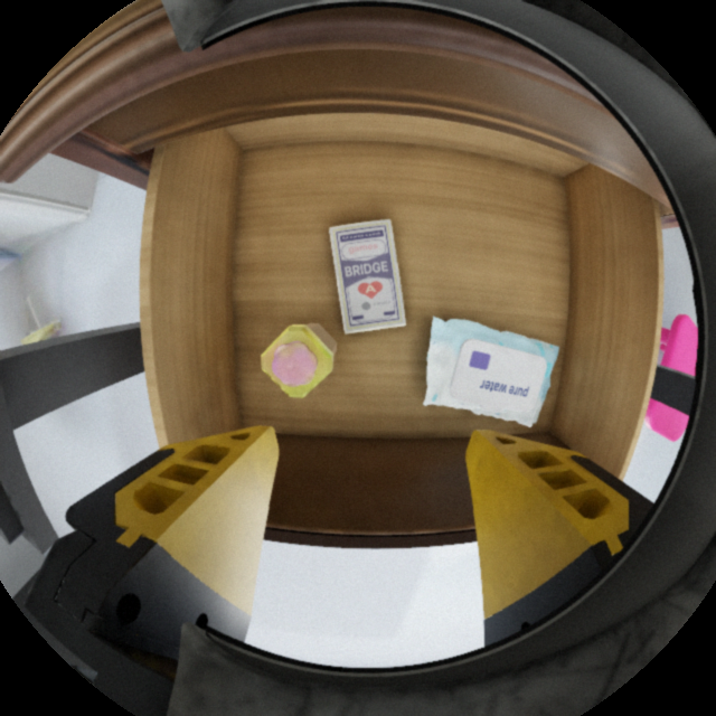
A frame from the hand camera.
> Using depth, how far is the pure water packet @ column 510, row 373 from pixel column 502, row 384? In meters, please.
0.012 meters.
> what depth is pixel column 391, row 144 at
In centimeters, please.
23.6 centimeters.
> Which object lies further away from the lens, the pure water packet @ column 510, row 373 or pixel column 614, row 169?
The pure water packet @ column 510, row 373.
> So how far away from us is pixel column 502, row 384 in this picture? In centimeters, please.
23.8 centimeters.
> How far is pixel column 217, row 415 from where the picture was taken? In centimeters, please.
24.3 centimeters.
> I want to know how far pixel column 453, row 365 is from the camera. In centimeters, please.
24.0 centimeters.
